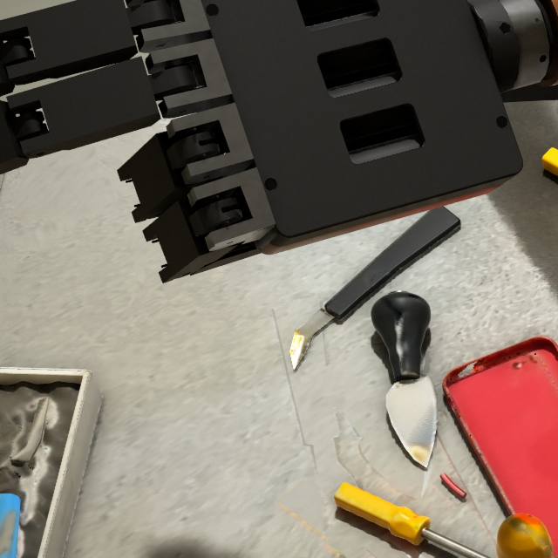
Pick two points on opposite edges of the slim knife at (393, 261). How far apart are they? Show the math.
Physical size ≈ 13.6 cm
Endpoints: (289, 352), (451, 211)
Size in the image = √((451 - 289)² + (352 - 211)²) = 215 px
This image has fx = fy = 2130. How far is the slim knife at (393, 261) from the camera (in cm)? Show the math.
Depth = focal length × physical size / size in the image = 2130 × 13.6 / 215 = 134.7 cm
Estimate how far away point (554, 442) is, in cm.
122.3
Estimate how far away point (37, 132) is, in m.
0.877
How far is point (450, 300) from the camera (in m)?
1.290
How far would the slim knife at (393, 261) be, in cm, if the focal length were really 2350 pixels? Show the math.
Depth = focal length × physical size / size in the image = 2350 × 13.6 / 215 = 148.7 cm
